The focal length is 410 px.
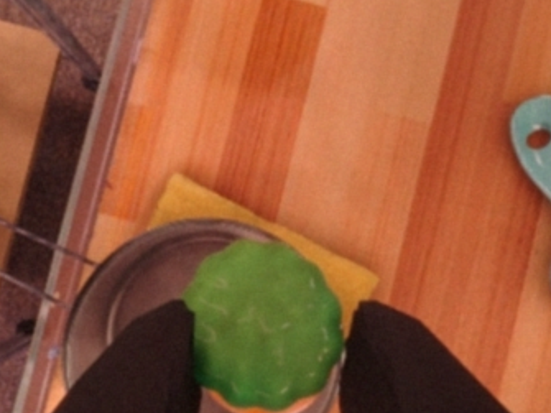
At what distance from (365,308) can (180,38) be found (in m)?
0.155

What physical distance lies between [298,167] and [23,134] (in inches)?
18.65

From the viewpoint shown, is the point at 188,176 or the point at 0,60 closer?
the point at 188,176

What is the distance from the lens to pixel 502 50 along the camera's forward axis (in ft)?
0.646

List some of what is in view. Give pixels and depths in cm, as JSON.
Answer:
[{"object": "silver metal saucepan", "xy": [145, 262], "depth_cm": 16.4}]

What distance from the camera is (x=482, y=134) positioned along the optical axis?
0.194 metres

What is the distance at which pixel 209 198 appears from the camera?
17.1 cm

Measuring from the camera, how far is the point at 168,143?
0.587ft

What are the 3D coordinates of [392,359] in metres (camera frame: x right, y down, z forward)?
(0.017, 0.023, 0.062)

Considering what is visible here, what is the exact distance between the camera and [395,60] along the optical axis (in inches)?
7.54

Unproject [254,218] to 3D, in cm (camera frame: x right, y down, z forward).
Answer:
(-1.0, 0.5, 17.2)

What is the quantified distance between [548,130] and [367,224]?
9.3cm

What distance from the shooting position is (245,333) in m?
0.067

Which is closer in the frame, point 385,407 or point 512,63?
point 385,407

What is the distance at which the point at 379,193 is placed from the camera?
0.614 ft

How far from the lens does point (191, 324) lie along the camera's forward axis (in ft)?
0.221

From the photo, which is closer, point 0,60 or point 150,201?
point 150,201

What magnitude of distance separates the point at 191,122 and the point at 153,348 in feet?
0.440
